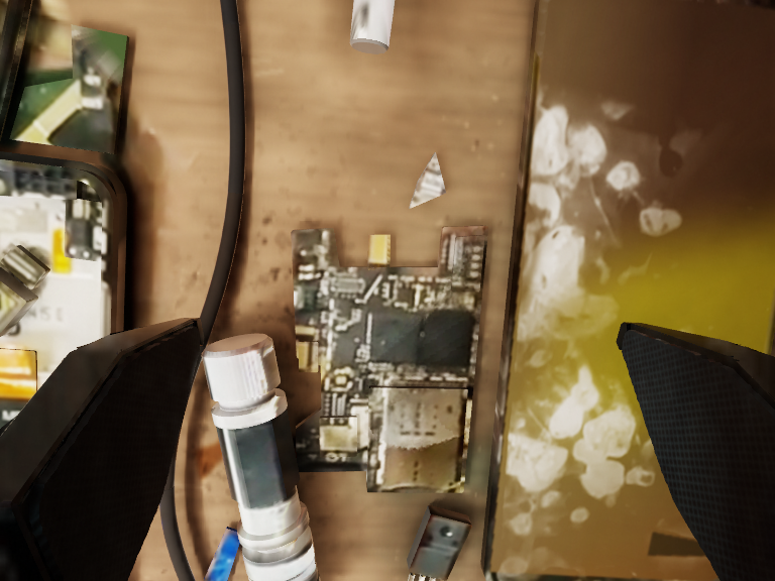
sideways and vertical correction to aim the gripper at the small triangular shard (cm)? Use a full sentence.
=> Aligning the claw with the small triangular shard in the gripper's own frame takes 0.6 centimeters right and 2.0 centimeters up.
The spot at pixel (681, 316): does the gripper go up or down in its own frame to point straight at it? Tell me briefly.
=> You'd move down.
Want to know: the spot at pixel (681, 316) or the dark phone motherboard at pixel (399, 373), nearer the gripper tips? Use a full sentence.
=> In the comparison of the spot at pixel (681, 316) and the dark phone motherboard, the gripper's nearest is the dark phone motherboard.
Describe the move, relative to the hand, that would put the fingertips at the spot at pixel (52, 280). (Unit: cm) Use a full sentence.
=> The displacement from the fingertips to the spot at pixel (52, 280) in the end-effector frame is 7.9 centimeters left, 0.2 centimeters up and 1.8 centimeters forward.
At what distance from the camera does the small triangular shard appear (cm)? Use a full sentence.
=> The small triangular shard has a depth from the camera of 12.8 centimeters.
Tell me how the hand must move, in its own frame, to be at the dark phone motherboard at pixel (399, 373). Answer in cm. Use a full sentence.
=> The gripper should go 0.2 centimeters left, 2.5 centimeters down and 1.8 centimeters forward.
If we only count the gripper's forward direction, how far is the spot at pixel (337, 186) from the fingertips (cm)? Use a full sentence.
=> The fingertips would come level with the spot at pixel (337, 186) after a forward move of 3.5 centimeters.
